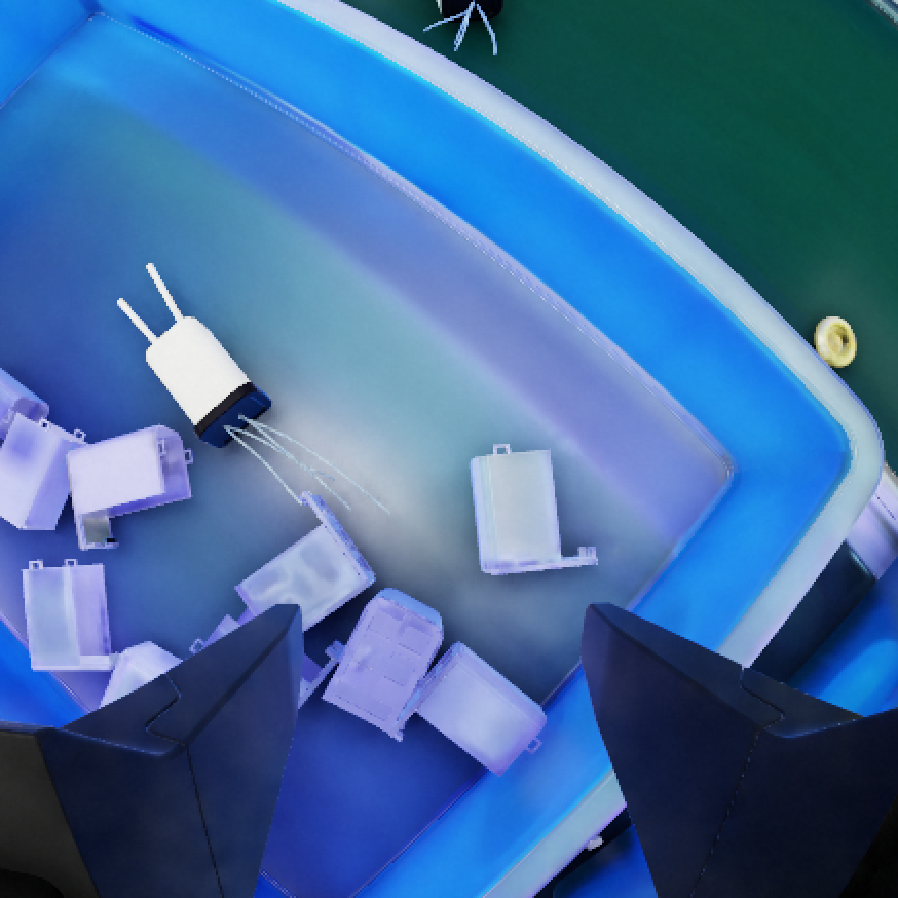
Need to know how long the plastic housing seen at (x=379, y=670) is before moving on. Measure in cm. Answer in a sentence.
Taking its longest dimension, the plastic housing seen at (x=379, y=670) measures about 4.4 centimeters.
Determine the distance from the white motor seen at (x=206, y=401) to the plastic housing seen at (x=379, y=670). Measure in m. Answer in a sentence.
The vector from the white motor seen at (x=206, y=401) to the plastic housing seen at (x=379, y=670) has a length of 0.110 meters.
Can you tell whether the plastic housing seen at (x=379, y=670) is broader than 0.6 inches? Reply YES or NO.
YES
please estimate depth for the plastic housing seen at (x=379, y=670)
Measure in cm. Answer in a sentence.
The plastic housing seen at (x=379, y=670) lies at roughly 20.3 centimeters from the camera.
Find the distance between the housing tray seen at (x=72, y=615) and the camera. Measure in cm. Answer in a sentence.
The housing tray seen at (x=72, y=615) sits 22.2 centimeters from the camera.
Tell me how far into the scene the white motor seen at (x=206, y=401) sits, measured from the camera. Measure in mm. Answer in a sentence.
The range from the camera to the white motor seen at (x=206, y=401) is 220 millimeters.
